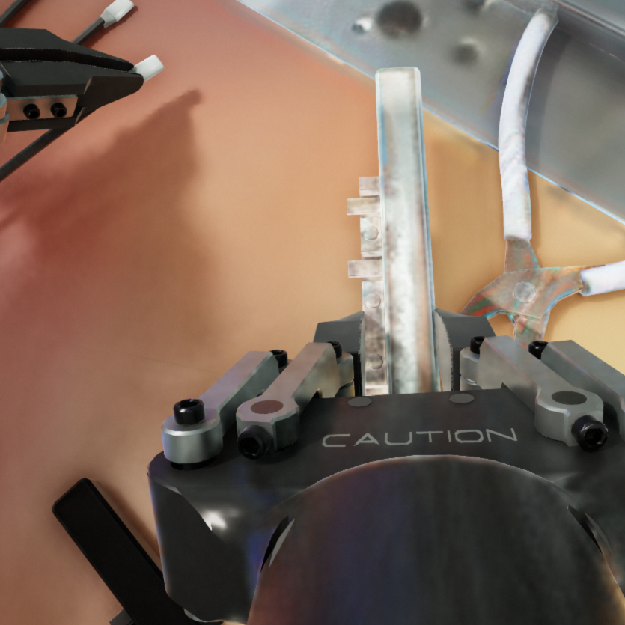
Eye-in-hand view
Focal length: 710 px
1. From the camera's point of view, how much farther is pixel <508, 104> than pixel <247, 602>?
6.7in
2. Let me know the depth of the whitish bar at <392, 351>.
8.7in
3. If I drew a straight line from pixel <544, 488> to the whitish bar at <392, 351>, how long would it be?
5.1in
4. Camera-wise, pixel <544, 488> or pixel <110, 584>, which is closer?
pixel <544, 488>
